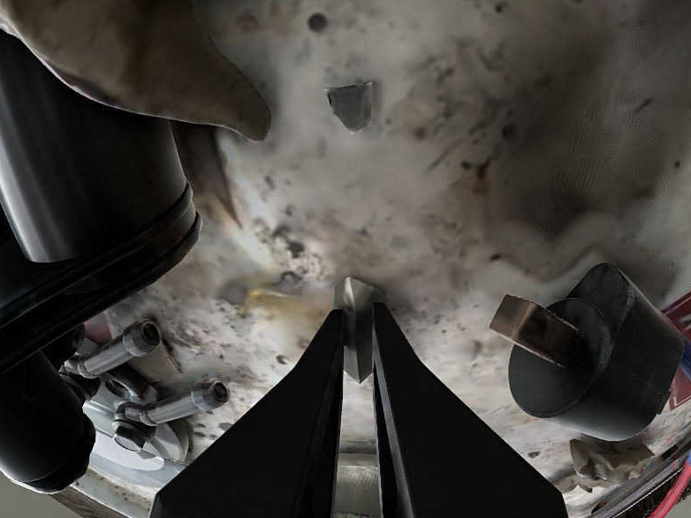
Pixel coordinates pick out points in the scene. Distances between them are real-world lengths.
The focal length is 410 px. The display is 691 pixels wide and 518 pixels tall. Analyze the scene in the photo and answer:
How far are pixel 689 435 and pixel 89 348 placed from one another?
314mm

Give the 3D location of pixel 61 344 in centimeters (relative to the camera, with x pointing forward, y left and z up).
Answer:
(9.9, 8.4, -2.6)

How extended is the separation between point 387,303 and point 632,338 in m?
0.07

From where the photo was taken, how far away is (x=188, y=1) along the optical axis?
0.195ft

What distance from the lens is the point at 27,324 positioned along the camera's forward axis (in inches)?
2.33

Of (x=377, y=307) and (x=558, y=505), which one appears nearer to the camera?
(x=558, y=505)

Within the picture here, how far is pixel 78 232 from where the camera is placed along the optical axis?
59 millimetres

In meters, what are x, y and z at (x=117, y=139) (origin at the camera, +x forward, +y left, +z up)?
(0.058, 0.038, 0.019)

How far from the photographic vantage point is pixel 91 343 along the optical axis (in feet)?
0.44

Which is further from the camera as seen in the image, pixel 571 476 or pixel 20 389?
pixel 571 476

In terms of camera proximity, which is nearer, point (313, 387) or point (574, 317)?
point (313, 387)

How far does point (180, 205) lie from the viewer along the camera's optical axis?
0.07 m

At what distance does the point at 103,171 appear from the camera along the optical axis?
58 mm

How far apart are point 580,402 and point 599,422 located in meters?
0.02

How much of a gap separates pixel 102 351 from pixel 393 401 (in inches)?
3.93

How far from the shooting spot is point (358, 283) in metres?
0.11

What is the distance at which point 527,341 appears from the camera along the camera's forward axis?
0.09 metres
